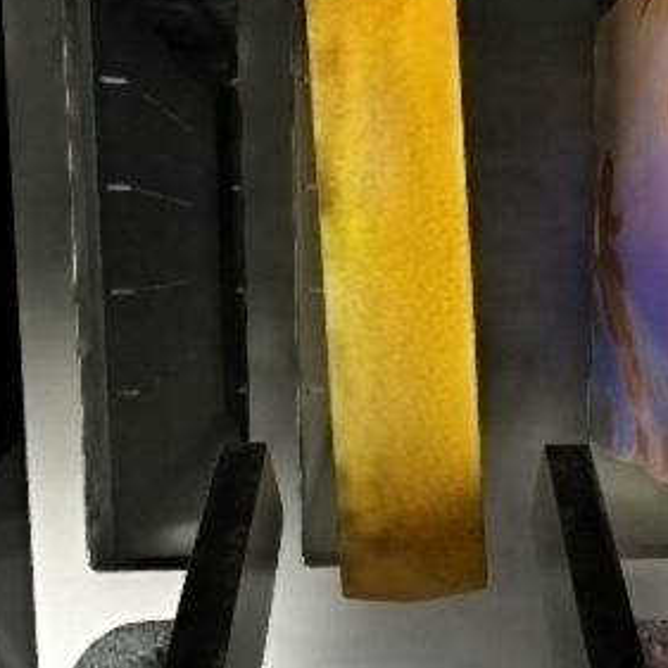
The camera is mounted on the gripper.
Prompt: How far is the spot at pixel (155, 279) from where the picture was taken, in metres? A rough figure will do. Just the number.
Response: 0.21

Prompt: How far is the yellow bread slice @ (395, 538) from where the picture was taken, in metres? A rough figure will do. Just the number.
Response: 0.10

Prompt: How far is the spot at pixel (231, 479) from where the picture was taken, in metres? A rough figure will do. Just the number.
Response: 0.10

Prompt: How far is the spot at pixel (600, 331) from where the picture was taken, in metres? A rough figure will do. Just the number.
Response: 0.15

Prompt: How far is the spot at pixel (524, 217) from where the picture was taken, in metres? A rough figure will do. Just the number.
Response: 0.14

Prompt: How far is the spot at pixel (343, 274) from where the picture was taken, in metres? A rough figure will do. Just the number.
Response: 0.10

